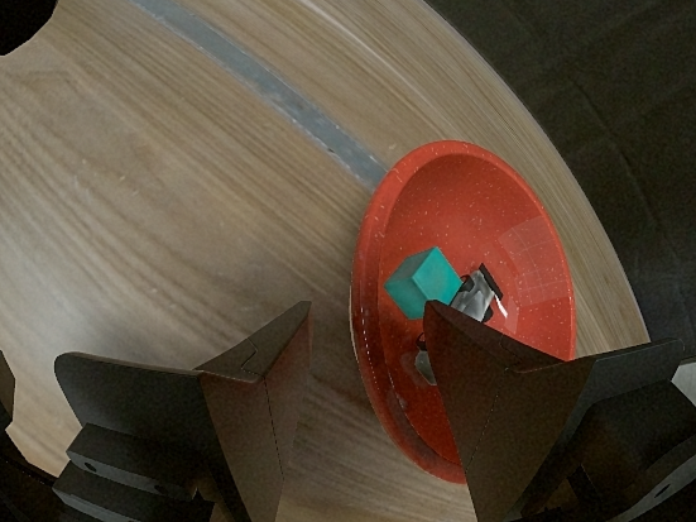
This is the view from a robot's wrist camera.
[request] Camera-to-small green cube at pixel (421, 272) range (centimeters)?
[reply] about 15 centimeters
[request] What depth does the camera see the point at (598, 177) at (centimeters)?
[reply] about 36 centimeters
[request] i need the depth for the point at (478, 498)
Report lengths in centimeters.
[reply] about 6 centimeters
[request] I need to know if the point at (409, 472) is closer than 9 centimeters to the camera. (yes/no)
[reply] no
